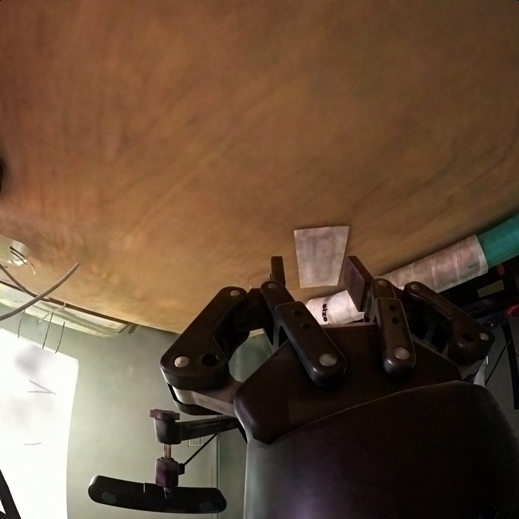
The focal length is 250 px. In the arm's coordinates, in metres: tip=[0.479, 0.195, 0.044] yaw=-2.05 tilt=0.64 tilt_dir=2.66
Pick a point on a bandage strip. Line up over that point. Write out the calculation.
Bandage strip: pixel (321, 243)
Spot straight below the gripper: (311, 250)
Error right in the picture ≈ 0.006 m
Error up in the picture ≈ 0.009 m
Picture right, in the arm's axes = (cos(yaw), sin(yaw)) = (cos(-2.05), sin(-2.05)) = (-0.461, -0.887)
Picture up, in the arm's axes = (-sin(yaw), cos(yaw)) = (0.887, -0.461)
Move = error right · picture right + error up · picture up = 0.006 · (-0.461, -0.887) + 0.009 · (0.887, -0.461) = (0.005, -0.009) m
Goal = tip + move = (0.479, 0.195) + (0.005, -0.009) = (0.484, 0.186) m
Length of the move = √(0.005² + (-0.009)²) = 0.010 m
Lined up already (within 0.02 m)? 0.010 < 0.02, so yes
